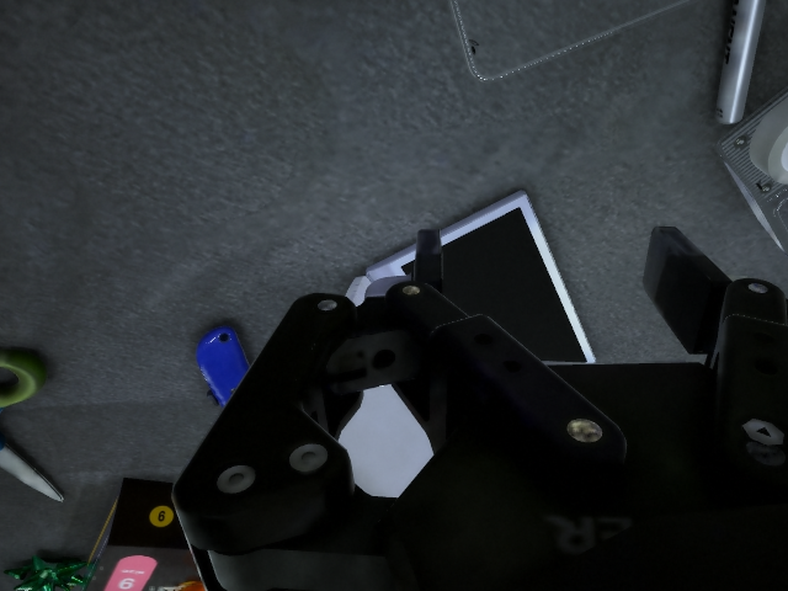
Give me the fingertip distance to the marker at (741, 16). In cm, please.
The fingertips are 20.6 centimeters from the marker at (741, 16).
fingers to the spot at (693, 115) how far
In cm, please.
Close to 21.4 centimeters.
For alignment with the spot at (21, 94), how much vertical motion in the tool frame does the gripper need, in cm?
It's 3.1 centimeters up.
My fingers vs the spot at (21, 94): how far apart, left to right, in cm?
22.4 centimeters left, more or less.
vertical offset of the spot at (67, 308) from the tool axis in the gripper's frame, in cm?
Move 9.5 centimeters down.
Report the distance the spot at (67, 308) lies ahead of the fingertips along the gripper's heading. In cm, please.
12.7 centimeters along the approach axis.
Sideways move to line up with the spot at (67, 308), please. In cm, please.
Probably 26.0 centimeters left.
